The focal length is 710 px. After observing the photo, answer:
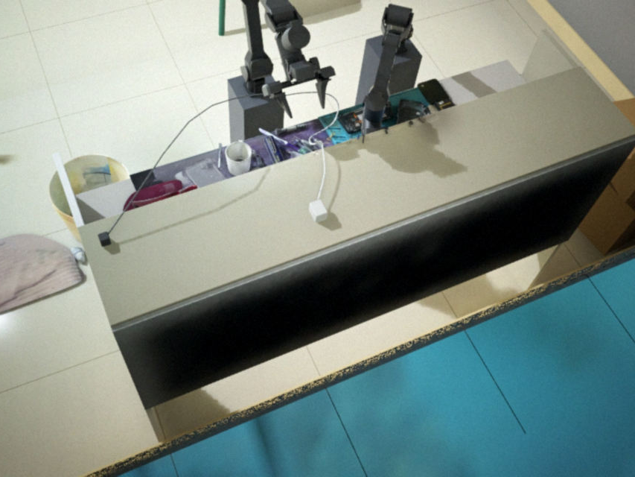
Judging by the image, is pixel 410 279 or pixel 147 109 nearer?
pixel 410 279

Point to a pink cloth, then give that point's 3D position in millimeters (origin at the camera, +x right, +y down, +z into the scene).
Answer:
(1, 274), at (-1181, 135, 2614)

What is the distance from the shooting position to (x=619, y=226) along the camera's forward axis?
8.996 ft

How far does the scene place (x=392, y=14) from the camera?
1.995 meters

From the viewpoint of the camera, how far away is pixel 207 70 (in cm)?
327.4

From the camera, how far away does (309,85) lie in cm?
326.9

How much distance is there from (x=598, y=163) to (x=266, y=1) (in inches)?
39.90

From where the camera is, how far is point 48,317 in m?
2.570

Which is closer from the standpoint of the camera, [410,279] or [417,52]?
[410,279]

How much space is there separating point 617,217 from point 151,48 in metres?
2.173

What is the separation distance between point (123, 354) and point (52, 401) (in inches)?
35.63

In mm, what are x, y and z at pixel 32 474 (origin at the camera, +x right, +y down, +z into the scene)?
(-929, 768, 2278)

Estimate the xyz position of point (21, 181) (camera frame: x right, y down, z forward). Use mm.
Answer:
(-1218, -234, 2874)

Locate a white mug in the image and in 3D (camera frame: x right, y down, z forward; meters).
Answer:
(240, 153), at (-0.223, -0.247, 2.048)

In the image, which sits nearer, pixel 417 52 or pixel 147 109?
pixel 417 52

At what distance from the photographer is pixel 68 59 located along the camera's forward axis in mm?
3247

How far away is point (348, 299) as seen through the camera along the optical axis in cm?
201.2

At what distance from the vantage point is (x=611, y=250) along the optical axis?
2893 millimetres

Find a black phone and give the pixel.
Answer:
(432, 96)

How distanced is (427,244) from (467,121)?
0.356 meters
